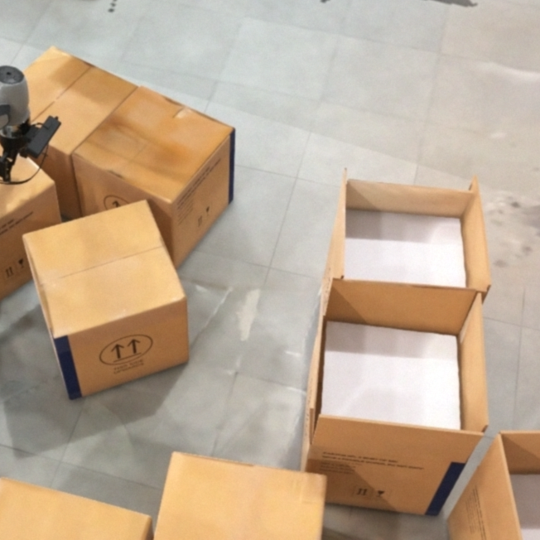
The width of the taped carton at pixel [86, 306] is 0.34 metres.
